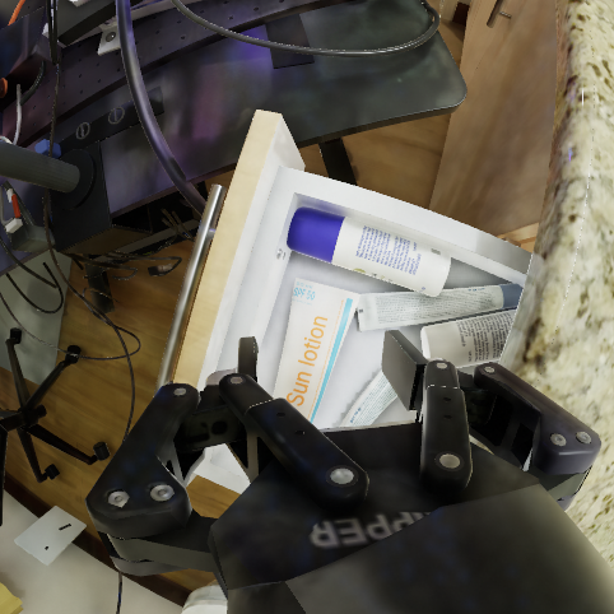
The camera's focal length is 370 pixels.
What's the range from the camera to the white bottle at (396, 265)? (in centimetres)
24.6 cm
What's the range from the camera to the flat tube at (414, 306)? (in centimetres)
26.9 cm
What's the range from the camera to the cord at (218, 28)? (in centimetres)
22.4 cm
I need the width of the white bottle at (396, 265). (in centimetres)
3.5 cm
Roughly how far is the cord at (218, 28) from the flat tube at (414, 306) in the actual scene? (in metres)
0.267 m
